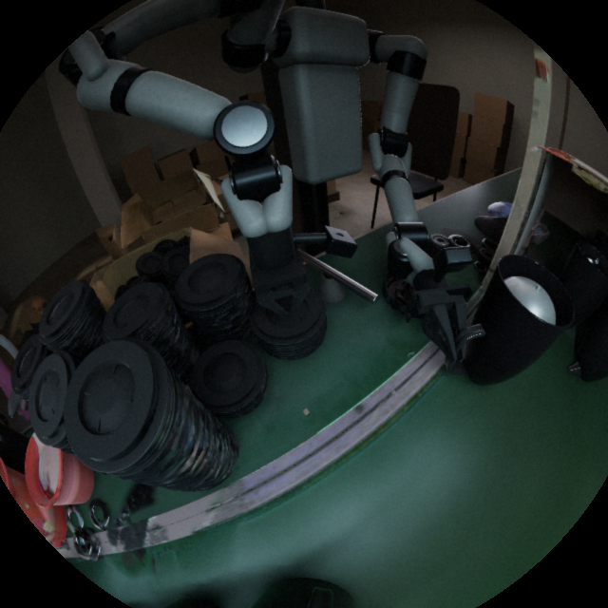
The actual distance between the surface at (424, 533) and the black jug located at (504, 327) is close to 28.1 centimeters.
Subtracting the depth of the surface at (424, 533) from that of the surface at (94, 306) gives 8.5 centimeters.
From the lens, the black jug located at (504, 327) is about 20.7 centimeters away.
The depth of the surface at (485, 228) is 57.4 centimeters.
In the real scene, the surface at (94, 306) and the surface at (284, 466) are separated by 36.1 centimeters, point to point.
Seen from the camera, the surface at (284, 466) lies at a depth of 27.1 centimeters.
